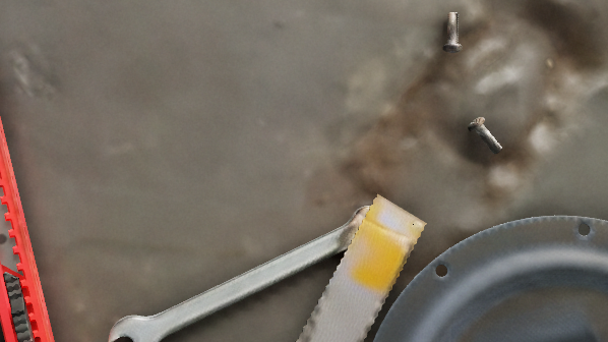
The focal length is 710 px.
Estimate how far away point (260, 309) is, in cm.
23.5
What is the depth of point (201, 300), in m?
0.23
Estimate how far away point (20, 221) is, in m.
0.22
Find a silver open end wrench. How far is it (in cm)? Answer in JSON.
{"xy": [183, 311], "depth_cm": 22.6}
